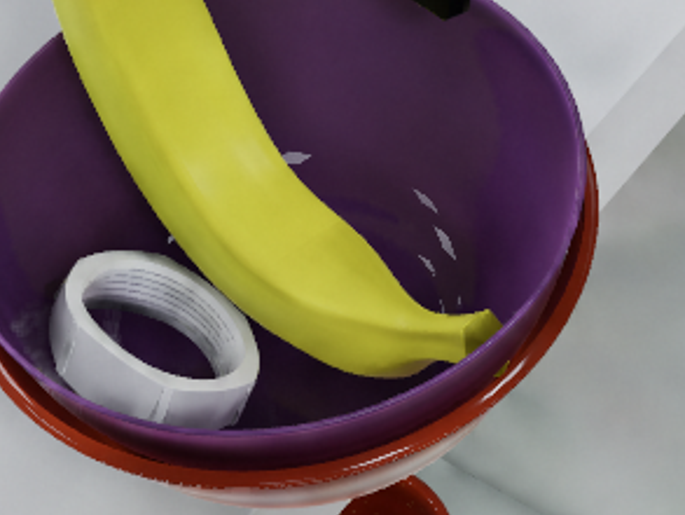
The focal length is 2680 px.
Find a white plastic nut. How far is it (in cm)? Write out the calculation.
Location: (94, 368)
Edges: (53, 304), (256, 372)
Size in the image = sqrt((256 - 53)^2 + (372 - 304)^2) = 214 px
Real size ≈ 5.4 cm
Depth = focal length * real size / size in the image = 2680 * 5.4 / 214 = 67.6 cm
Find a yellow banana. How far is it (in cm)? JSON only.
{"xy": [148, 47], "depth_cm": 66.7}
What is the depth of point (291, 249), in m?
0.675
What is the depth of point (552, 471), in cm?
108.1
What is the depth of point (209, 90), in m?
0.677
